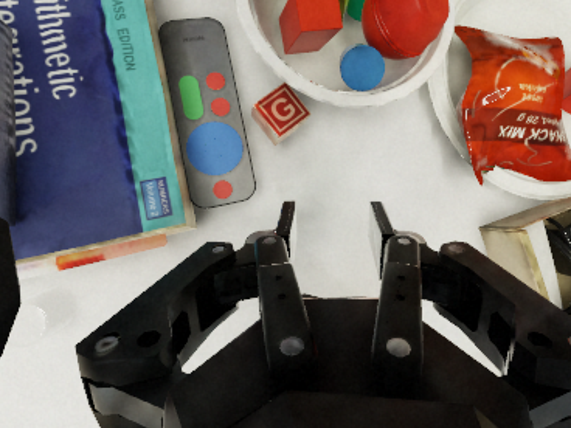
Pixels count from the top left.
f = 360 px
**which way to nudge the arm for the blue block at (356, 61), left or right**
right

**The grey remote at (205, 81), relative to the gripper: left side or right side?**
left

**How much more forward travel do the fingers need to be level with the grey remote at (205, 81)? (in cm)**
10.1 cm

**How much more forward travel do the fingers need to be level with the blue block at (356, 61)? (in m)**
0.078 m

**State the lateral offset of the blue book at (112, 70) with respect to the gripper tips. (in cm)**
13.1 cm to the left

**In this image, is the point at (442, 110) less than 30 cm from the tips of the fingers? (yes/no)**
yes

